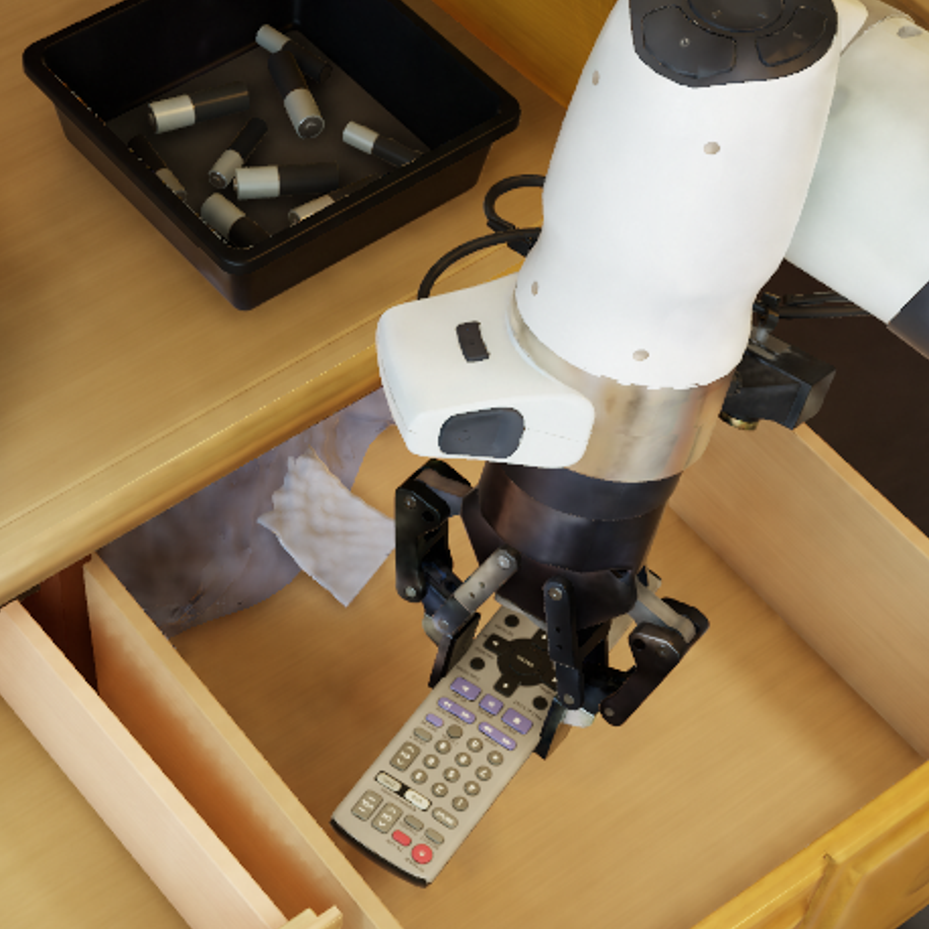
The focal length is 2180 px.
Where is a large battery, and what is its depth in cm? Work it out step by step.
Position in the image: (325, 173)
Edge pixels: (233, 184), (338, 176)
Size in the image = sqrt((338 - 233)**2 + (184 - 176)**2) = 105 px
True size ~ 5.0 cm
Depth = focal length * true size / size in the image = 2180 * 5.0 / 105 = 103.8 cm
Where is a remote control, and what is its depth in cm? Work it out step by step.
Position in the image: (435, 812)
Edge pixels: (413, 712), (507, 784)
Size in the image = sqrt((507 - 413)**2 + (784 - 712)**2) = 118 px
True size ~ 5.2 cm
Depth = focal length * true size / size in the image = 2180 * 5.2 / 118 = 96.1 cm
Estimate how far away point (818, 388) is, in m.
0.872
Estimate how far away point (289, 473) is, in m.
1.141
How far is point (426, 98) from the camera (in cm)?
105.1
